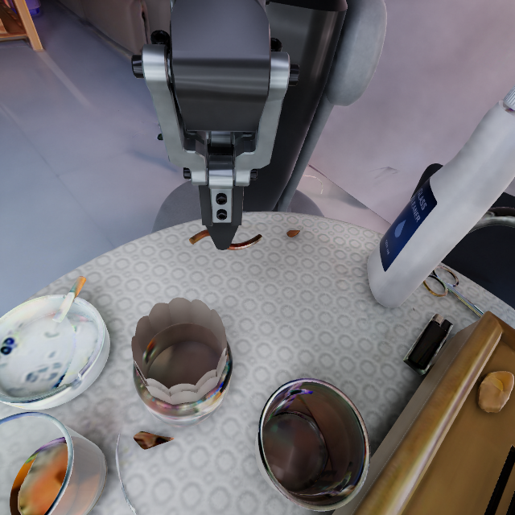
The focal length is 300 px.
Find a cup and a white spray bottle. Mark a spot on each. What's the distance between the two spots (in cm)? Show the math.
Cup: at (167, 354), depth: about 27.6 cm
White spray bottle: at (438, 231), depth: about 25.7 cm
Gap in the image plane: about 25.8 cm
Depth gap = 27.6 - 25.7 = 1.9 cm
Straight-line distance = sqrt(gap in the image plane^2 + depth gap^2) = sqrt(25.8^2 + 1.9^2) = 25.9 cm
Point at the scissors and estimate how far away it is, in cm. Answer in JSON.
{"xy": [455, 294], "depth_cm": 36.5}
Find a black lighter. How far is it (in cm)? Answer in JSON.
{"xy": [428, 339], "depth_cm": 31.7}
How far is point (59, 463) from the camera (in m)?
0.194
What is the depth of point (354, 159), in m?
1.379
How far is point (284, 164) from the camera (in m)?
0.572
